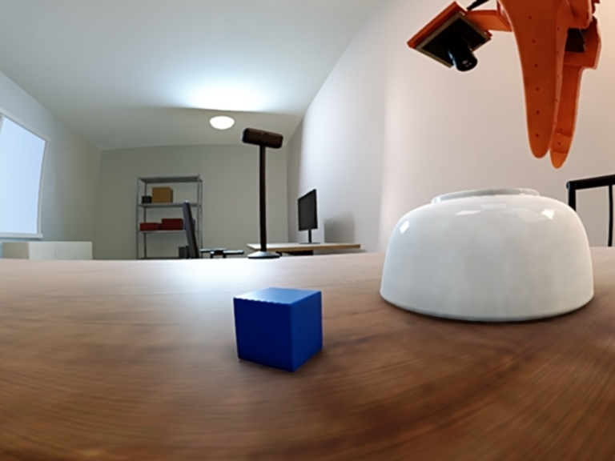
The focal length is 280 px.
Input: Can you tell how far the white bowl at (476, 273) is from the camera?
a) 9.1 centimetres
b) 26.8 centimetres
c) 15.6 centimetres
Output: a
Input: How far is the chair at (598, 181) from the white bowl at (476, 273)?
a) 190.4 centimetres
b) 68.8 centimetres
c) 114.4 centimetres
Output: b
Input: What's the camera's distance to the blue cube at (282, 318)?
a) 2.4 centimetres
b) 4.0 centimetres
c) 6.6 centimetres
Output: c
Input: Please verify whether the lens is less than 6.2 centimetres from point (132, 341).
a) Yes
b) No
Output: b
